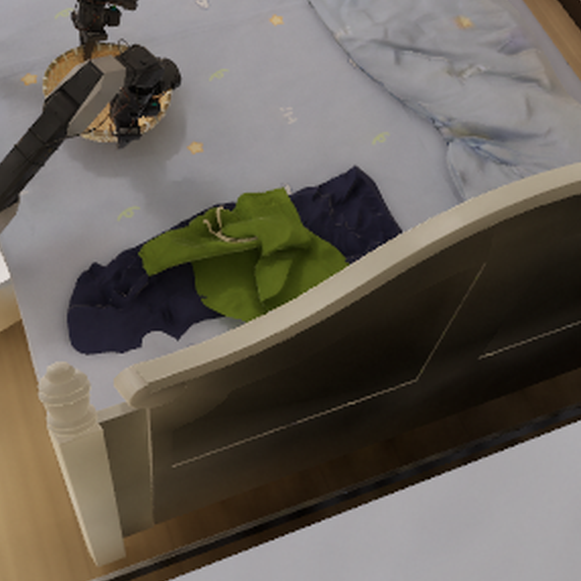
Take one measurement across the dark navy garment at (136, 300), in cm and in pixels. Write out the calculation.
Actual size ≈ 27.6 cm
Edges: (69, 330), (194, 275)
Size in the image = √((194 − 69)² + (330 − 275)²) = 137 px
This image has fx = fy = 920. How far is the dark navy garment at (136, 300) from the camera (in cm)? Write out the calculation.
Depth = focal length × actual size / size in the image = 920 × 27.6 / 137 = 185.3 cm
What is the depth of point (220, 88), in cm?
220.5
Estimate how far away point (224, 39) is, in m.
2.289
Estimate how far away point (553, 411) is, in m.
2.332
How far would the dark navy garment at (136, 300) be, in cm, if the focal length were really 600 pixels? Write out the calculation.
Depth = focal length × actual size / size in the image = 600 × 27.6 / 137 = 120.9 cm
